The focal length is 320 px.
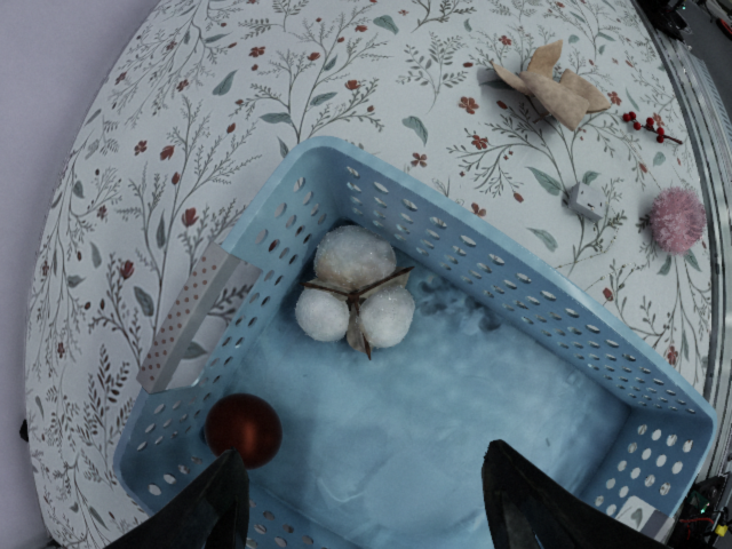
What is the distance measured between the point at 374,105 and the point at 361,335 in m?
0.171

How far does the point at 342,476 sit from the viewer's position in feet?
0.605

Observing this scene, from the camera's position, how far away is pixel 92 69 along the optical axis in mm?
254

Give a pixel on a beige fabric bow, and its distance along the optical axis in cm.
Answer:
(570, 110), 17.3 cm

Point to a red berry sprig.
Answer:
(633,118)

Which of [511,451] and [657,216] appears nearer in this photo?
[511,451]

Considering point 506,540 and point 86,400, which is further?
point 86,400

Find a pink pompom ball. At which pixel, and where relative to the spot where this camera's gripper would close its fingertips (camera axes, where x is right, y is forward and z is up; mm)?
(671, 228), offset (238, 87, 95)

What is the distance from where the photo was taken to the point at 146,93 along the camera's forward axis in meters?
0.250

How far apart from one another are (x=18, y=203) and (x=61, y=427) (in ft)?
0.816

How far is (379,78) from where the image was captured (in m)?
0.231

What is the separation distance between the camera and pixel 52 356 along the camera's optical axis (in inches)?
8.35

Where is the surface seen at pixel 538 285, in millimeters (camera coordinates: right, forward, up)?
(74, 126, -5)

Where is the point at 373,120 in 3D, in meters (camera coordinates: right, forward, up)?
(0.006, 0.224, 0.115)

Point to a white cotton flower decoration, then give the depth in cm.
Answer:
(357,281), 17.9 cm

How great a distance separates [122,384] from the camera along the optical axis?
20.4 centimetres

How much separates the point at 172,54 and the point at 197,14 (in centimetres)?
7.5

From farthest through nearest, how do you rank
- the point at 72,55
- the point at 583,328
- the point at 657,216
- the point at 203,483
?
1. the point at 72,55
2. the point at 657,216
3. the point at 583,328
4. the point at 203,483

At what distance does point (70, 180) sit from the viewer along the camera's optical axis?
9.52 inches

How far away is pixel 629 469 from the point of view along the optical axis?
14.2 centimetres

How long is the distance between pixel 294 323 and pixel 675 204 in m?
0.301
